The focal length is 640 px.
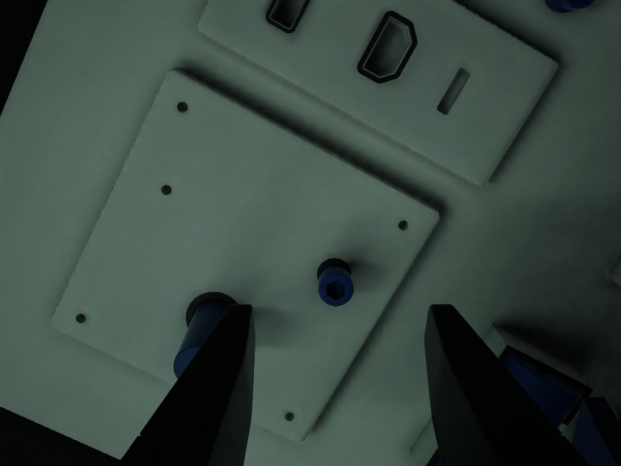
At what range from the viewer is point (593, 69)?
23.2cm

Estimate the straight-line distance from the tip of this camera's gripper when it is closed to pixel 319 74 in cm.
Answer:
12.4

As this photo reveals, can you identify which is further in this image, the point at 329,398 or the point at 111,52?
the point at 329,398

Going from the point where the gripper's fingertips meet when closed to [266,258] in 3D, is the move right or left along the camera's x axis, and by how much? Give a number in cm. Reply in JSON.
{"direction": "left", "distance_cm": 2.2}

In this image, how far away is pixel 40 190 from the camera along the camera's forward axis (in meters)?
0.24

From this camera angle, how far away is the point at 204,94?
0.23 metres

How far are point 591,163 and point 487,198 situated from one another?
4.0 centimetres

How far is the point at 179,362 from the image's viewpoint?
0.21 m

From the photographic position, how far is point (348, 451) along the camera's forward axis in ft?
0.90

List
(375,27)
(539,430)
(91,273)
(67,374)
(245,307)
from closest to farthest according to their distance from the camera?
(539,430), (245,307), (375,27), (91,273), (67,374)

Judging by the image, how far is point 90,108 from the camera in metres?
0.23

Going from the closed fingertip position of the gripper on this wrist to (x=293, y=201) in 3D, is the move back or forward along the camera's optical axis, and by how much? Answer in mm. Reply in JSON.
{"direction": "forward", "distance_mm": 113}

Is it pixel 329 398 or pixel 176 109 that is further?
pixel 329 398

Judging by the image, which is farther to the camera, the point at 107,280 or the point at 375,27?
the point at 107,280

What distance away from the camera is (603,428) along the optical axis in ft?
0.51

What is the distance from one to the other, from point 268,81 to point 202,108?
0.03 metres

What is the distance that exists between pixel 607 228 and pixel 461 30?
0.10 m

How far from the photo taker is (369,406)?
0.27 m

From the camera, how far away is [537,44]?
0.753 feet

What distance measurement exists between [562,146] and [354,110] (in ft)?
0.26

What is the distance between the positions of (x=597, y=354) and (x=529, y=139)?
94 mm

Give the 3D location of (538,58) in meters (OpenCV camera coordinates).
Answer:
(0.079, -0.060, 0.223)

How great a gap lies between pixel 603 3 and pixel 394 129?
3.36 inches

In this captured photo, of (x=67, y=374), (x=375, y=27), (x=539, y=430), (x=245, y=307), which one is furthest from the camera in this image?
(x=67, y=374)

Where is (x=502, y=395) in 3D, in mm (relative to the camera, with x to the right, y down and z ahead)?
(29, 24, 96)

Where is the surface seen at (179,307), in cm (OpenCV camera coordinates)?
(-5.0, 2.9, 24.6)

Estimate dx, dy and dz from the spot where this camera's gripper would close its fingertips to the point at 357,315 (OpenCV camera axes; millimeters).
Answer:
(13, 15, 125)
